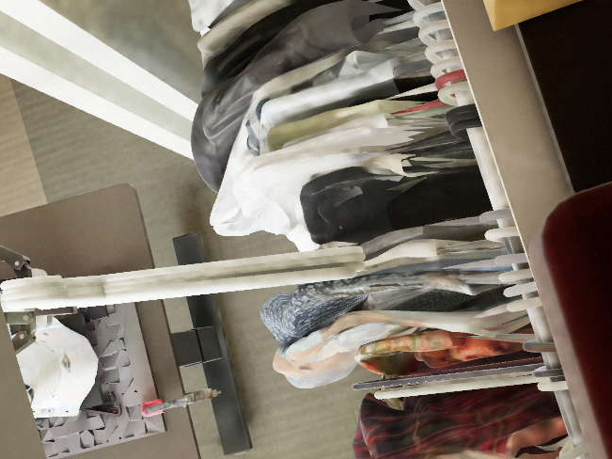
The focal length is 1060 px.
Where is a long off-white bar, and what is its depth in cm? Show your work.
Pixel: (31, 292)
Opposite edges: (3, 295), (365, 265)
Size in the image = sqrt((365 - 3)^2 + (295 - 265)^2) = 363 px
Actual size ≈ 30.7 cm
Distance from the camera = focal length * actual size / size in the image = 1060 * 30.7 / 363 = 89.6 cm
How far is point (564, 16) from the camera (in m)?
0.830
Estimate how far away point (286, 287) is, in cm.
268.9
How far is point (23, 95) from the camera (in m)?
2.811
